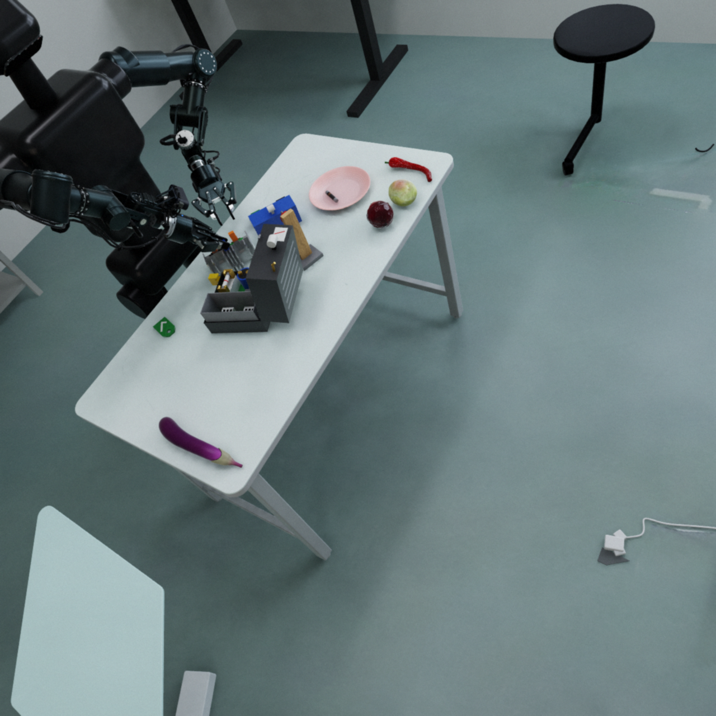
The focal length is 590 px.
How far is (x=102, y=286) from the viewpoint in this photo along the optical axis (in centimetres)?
303.8

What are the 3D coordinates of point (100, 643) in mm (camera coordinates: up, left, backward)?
(-582, 525, -1215)

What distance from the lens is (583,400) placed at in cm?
203.4

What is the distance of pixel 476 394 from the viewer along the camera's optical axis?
2150mm

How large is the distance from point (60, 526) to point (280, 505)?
0.527 metres

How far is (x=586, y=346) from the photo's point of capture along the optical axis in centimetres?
214.6

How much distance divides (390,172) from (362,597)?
4.324 ft

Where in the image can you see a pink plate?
[352,190]

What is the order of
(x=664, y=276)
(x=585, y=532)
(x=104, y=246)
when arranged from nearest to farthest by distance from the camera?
1. (x=585, y=532)
2. (x=664, y=276)
3. (x=104, y=246)

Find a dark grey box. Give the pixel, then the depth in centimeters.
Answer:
(268, 286), 141.0 centimeters

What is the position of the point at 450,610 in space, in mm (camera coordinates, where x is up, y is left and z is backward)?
(-750, -275, -1767)

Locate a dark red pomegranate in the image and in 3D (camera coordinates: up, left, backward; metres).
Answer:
[375, 212], at (0.398, -0.047, -1.632)

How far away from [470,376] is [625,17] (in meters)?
1.594

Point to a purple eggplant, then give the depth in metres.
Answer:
(187,441), 1.387 metres

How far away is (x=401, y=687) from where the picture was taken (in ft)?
5.534

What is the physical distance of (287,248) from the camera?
145.7 cm

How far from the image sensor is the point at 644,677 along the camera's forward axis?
1558mm

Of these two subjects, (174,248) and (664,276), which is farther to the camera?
(664,276)

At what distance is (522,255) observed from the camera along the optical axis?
245.9 centimetres

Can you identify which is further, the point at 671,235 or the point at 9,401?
the point at 9,401

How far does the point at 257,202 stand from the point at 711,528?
167.7 cm
